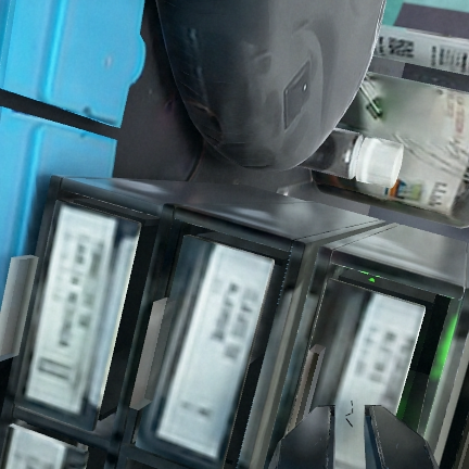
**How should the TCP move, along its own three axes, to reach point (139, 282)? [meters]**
Left by 0.059 meters, down by 0.010 meters, forward by 0.068 meters.

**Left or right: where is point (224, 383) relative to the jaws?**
Left.

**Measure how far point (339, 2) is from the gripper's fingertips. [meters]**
0.158 meters.

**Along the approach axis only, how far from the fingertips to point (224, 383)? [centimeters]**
1.1 centimeters.

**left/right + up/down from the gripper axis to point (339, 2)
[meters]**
Left by 0.001 meters, up by 0.058 meters.

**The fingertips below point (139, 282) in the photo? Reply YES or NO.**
YES.

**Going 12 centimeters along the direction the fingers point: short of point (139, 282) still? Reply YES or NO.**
NO.

